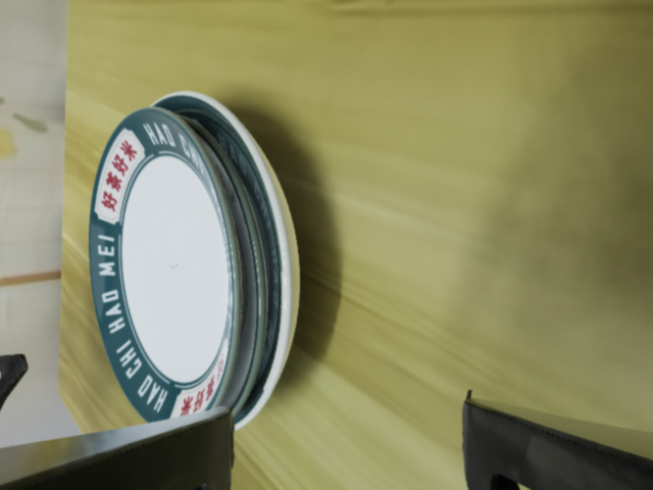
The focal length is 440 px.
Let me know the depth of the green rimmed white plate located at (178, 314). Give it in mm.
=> roughly 278 millimetres
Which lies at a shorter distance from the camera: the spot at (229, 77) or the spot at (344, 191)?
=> the spot at (344, 191)
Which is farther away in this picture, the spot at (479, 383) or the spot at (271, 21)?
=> the spot at (271, 21)
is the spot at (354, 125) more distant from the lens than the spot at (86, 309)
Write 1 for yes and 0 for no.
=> 0
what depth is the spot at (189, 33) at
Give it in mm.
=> roughly 323 millimetres
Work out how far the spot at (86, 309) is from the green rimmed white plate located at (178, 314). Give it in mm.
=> roughly 316 millimetres
